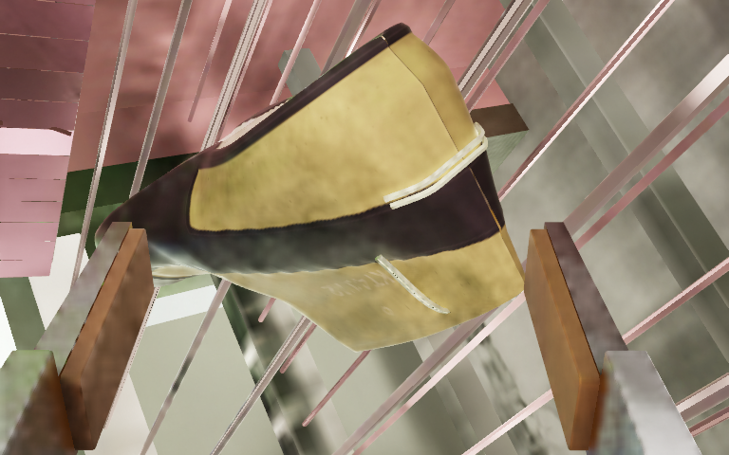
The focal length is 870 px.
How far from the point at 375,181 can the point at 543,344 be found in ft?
0.346

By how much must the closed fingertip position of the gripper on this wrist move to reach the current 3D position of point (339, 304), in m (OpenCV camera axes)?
(-0.004, 0.023, 0.153)

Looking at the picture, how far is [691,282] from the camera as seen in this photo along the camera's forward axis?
1.597ft

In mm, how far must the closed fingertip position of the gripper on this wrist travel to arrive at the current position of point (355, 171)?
81

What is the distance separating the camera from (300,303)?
0.345 m

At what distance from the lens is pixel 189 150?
40.58 inches

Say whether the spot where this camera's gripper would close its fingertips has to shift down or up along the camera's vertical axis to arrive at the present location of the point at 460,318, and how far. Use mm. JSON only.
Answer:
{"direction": "down", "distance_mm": 24}

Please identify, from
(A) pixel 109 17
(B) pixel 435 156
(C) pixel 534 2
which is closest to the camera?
(B) pixel 435 156

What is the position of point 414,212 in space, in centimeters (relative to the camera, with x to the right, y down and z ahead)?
(1.5, -0.4, 25.7)

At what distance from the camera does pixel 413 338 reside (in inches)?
12.57

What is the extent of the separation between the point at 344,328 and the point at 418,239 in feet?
0.293

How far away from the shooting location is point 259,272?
0.320 metres

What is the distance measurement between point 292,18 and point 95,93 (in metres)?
0.241

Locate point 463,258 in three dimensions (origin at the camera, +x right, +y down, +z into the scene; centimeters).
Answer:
(3.0, 0.9, 26.7)

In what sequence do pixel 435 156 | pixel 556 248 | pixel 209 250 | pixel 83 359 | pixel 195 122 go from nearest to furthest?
1. pixel 83 359
2. pixel 556 248
3. pixel 435 156
4. pixel 209 250
5. pixel 195 122

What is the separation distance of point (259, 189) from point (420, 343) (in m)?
0.469

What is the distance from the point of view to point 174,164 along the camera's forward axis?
1006mm

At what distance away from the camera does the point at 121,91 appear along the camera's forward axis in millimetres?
1001

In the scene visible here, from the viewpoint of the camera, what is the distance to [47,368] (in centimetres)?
12.7

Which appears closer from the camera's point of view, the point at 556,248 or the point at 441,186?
the point at 556,248

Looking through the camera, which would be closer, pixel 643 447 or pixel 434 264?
pixel 643 447

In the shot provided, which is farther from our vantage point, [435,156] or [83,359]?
[435,156]

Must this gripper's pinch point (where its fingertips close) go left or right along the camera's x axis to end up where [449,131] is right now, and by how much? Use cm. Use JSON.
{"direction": "right", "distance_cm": 3.0}

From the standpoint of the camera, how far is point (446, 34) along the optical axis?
3.931ft

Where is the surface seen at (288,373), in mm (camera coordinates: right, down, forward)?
(-85, 161, 969)

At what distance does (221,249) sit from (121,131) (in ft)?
2.420
